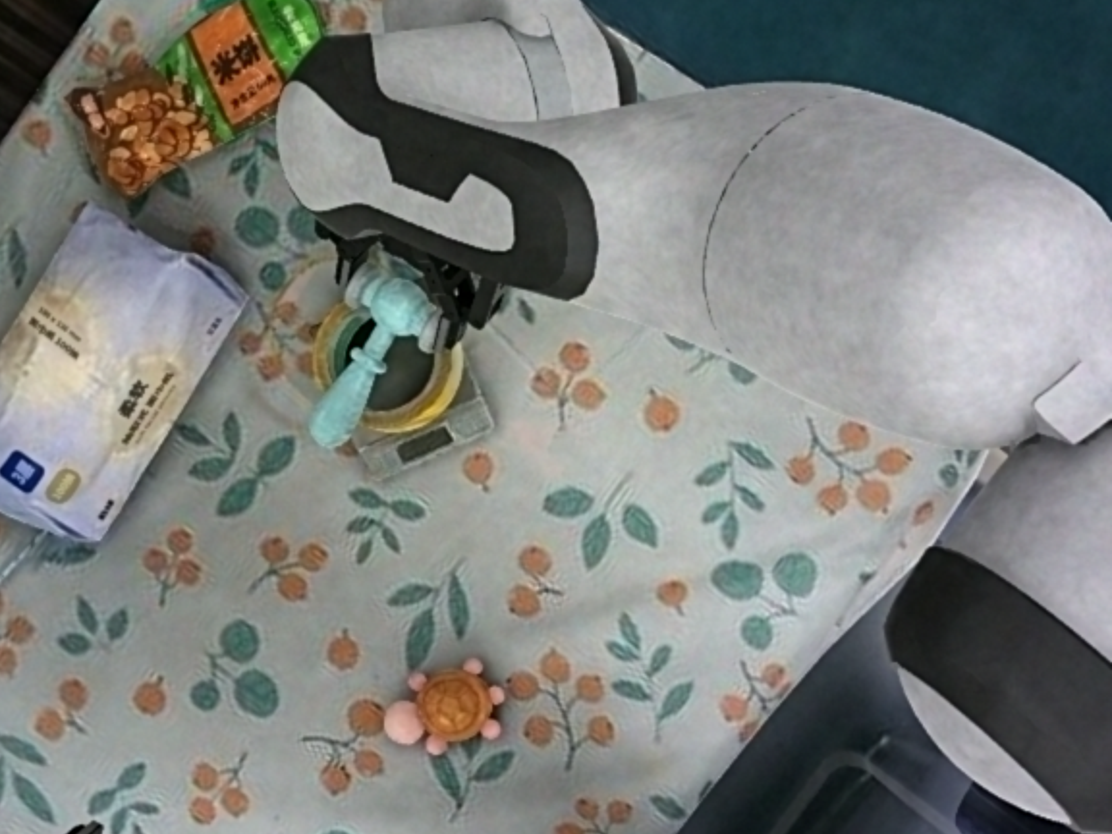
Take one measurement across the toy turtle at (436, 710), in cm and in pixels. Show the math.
Actual span ≈ 8.7 cm
Endpoints: (384, 725), (503, 693)
Span in the image = √((503 - 384)² + (725 - 693)²) = 123 px
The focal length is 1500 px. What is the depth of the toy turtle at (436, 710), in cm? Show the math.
Depth = focal length × actual span / span in the image = 1500 × 8.7 / 123 = 106.1 cm
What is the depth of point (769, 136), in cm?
51.8
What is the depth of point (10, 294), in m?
1.185
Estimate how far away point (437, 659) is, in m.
1.074
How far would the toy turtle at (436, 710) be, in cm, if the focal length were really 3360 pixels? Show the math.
Depth = focal length × actual span / span in the image = 3360 × 8.7 / 123 = 237.7 cm
